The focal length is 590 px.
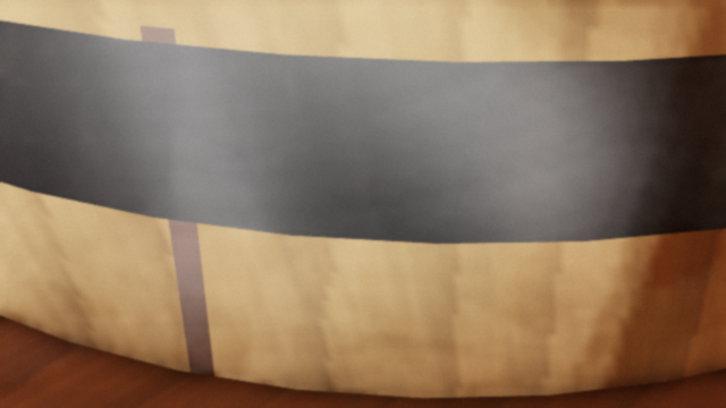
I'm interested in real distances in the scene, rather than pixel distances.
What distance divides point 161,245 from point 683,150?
2.0 centimetres

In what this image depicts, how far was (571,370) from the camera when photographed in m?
0.03

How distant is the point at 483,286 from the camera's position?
24mm

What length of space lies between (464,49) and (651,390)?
0.063 feet

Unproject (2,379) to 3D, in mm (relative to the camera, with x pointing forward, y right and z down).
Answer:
(28, -17, 8)

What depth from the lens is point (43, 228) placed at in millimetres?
26

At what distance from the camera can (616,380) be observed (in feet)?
0.09

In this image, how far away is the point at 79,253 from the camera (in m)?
0.03

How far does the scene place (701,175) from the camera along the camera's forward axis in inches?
0.86

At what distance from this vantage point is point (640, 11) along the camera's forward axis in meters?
0.02

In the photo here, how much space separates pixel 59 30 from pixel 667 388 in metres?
0.03

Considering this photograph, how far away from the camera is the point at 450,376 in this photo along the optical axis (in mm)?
27

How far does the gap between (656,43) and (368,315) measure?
0.01 meters

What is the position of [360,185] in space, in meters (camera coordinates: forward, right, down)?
(0.022, 0.000, -0.001)

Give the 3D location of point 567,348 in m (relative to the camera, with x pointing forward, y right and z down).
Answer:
(0.026, 0.009, 0.006)

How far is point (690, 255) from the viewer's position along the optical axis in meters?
0.02
